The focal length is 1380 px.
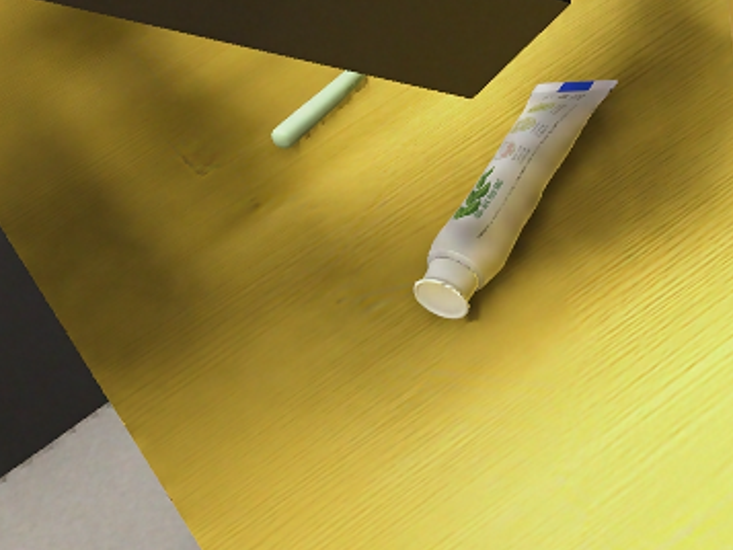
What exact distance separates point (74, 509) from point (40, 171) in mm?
962

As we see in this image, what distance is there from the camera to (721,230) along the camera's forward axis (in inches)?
26.18

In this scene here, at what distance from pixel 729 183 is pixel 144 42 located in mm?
493

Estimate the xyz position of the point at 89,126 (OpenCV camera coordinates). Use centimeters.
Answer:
(-19.0, -10.2, 95.9)

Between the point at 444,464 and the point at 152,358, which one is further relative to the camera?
the point at 152,358

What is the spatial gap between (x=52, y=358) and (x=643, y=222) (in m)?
1.309

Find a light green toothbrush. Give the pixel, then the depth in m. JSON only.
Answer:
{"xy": [309, 118], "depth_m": 0.848}

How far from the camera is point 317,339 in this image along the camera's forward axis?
0.715 m

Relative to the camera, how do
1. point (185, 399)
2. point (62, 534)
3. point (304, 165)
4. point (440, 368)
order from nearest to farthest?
1. point (440, 368)
2. point (185, 399)
3. point (304, 165)
4. point (62, 534)

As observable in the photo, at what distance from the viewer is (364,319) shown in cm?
71.4

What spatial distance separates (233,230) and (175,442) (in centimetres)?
15.8

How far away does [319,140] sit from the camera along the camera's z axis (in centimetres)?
84.6

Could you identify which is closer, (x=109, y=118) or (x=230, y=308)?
(x=230, y=308)

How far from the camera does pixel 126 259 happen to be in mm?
829

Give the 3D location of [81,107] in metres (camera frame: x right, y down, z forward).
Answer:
(-0.200, -0.117, 0.982)

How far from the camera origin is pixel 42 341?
1.850 metres

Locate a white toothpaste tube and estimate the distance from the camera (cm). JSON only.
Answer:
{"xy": [497, 230], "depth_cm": 68.9}

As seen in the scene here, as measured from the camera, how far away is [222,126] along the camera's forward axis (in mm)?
897

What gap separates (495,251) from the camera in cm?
68.5
